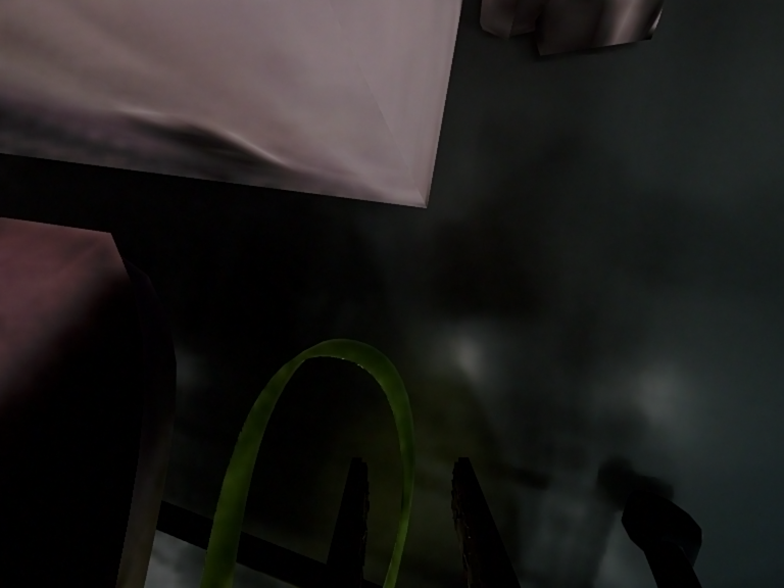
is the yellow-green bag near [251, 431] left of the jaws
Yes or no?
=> Yes
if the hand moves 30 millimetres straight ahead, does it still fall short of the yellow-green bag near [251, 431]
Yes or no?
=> No
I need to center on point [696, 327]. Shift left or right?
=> Right
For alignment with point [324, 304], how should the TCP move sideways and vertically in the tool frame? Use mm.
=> Left 77 millimetres, up 30 millimetres
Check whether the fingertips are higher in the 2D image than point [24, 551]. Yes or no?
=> Yes
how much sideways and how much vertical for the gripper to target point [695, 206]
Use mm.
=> Right 224 millimetres, up 122 millimetres
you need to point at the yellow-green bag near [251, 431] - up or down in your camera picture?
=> Up
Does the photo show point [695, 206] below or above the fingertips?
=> Above
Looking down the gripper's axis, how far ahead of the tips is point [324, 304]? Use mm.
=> Around 179 millimetres
